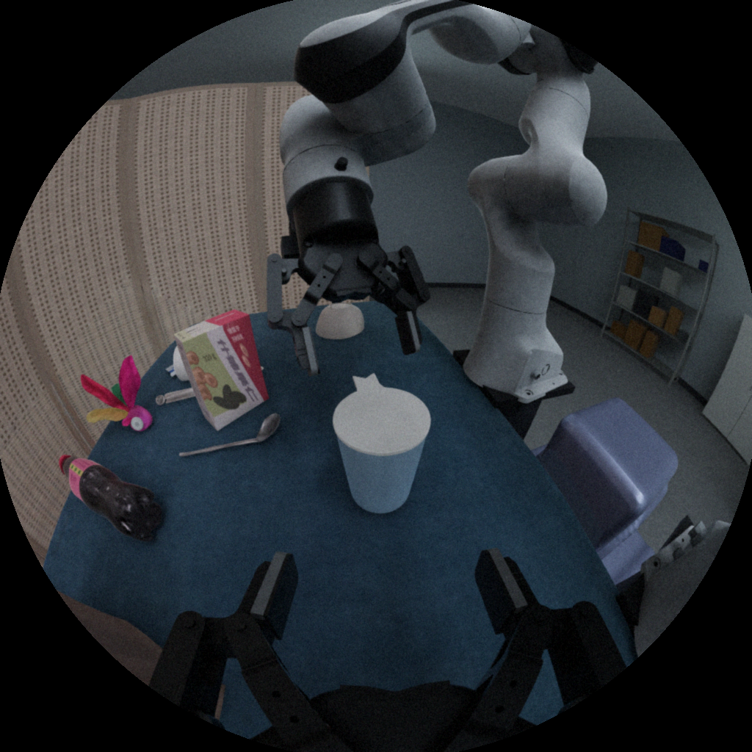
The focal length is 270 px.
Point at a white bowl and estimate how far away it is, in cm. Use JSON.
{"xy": [333, 326], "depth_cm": 58.0}
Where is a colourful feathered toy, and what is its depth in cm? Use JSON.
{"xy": [131, 383], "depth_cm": 30.3}
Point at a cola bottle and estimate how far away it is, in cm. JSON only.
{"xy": [98, 482], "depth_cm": 16.7}
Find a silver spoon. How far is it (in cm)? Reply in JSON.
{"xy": [265, 432], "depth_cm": 31.8}
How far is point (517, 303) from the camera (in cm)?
34.2
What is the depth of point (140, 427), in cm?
31.2
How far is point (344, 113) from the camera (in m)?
0.154
